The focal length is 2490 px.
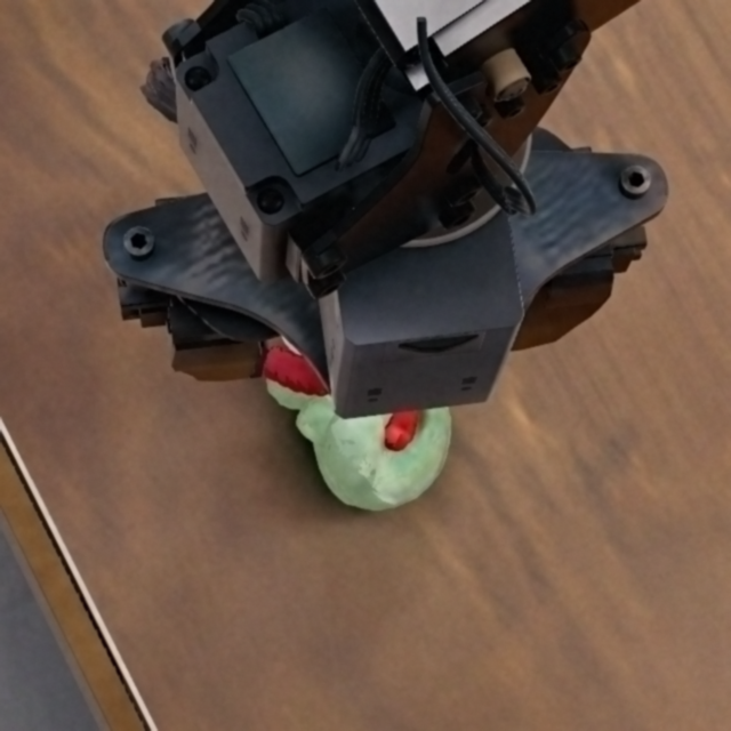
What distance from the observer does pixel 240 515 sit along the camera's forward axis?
1.767 ft

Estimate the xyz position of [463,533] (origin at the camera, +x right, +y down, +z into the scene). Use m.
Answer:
(0.021, 0.037, 0.540)

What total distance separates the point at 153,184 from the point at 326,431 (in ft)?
0.270

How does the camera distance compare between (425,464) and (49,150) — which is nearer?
(425,464)

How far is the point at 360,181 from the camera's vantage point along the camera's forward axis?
1.207 ft

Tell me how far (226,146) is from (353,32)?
26 millimetres

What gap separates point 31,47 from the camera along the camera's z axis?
565 millimetres

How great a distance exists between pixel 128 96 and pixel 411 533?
11.9cm

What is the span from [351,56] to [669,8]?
222 mm

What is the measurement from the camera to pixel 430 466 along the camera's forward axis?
0.521m

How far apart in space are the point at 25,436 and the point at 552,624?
12.1 centimetres

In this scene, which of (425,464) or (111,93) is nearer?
(425,464)

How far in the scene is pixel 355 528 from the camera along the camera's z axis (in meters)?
0.539

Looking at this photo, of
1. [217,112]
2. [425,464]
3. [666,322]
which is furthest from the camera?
[666,322]

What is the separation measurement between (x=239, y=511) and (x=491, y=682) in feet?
0.215

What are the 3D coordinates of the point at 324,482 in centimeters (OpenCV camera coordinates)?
(-0.9, 2.5, 54.1)

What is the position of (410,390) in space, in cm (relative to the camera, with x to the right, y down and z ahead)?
(0.8, 0.4, 42.7)

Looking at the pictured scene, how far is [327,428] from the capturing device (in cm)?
51.0

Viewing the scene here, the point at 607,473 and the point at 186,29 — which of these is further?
the point at 607,473

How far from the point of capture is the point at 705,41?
1.881 feet

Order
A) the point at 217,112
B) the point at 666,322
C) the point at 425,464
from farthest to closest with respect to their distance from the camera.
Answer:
1. the point at 666,322
2. the point at 425,464
3. the point at 217,112

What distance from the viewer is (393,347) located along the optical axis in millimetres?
398

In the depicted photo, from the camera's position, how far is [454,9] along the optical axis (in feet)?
1.079
